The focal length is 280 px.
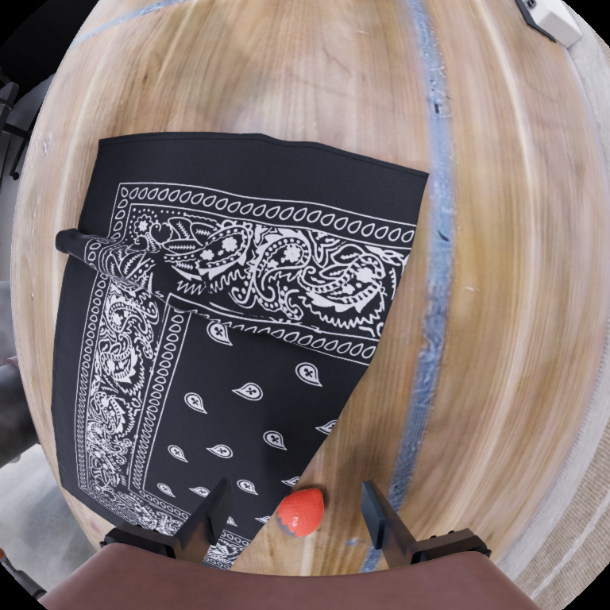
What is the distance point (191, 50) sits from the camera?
0.17m

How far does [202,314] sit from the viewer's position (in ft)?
0.62

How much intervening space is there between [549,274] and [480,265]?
0.285 feet

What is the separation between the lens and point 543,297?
0.18 metres

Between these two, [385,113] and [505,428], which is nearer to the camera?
[385,113]

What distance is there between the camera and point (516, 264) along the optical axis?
18.1 cm

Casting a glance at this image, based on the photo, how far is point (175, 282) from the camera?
0.577 ft

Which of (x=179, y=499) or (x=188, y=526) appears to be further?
(x=179, y=499)

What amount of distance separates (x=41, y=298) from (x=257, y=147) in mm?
274

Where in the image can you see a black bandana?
(181, 392)

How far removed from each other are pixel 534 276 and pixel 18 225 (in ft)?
1.82

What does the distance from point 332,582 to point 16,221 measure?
431 millimetres

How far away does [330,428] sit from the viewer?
200 mm

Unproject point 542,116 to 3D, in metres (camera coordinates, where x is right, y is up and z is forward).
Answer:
(0.246, 0.196, 0.159)

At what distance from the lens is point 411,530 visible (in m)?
0.22

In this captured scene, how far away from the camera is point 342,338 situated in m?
0.19

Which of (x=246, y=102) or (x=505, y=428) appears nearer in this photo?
(x=246, y=102)

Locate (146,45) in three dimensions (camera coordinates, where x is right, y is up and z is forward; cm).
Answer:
(-17.0, 27.8, 16.4)
